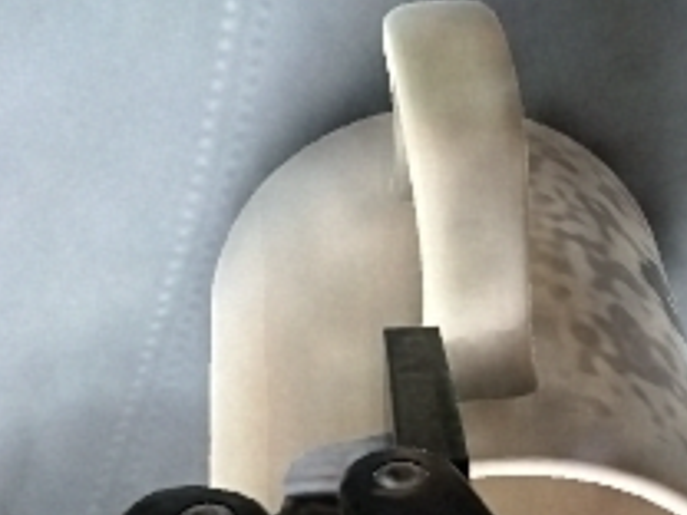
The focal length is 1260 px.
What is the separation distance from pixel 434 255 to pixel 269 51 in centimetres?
8.9

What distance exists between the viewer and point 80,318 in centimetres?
27.3

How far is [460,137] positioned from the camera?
169 mm

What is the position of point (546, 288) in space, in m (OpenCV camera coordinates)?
(0.033, 0.005, 0.205)

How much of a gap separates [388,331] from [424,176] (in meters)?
0.022

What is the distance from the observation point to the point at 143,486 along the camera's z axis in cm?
31.0

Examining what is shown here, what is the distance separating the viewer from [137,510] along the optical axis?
0.385 feet

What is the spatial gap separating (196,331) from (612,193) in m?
0.098

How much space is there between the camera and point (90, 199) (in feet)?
0.832

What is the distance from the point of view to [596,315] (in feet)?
0.669

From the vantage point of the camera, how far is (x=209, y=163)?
0.852 feet

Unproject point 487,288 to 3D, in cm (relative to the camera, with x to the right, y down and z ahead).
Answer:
(2.0, 0.4, 17.4)

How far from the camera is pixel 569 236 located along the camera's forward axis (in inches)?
8.72

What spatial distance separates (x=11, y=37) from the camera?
221 millimetres

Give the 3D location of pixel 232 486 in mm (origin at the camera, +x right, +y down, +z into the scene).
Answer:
(-17, 36, 202)
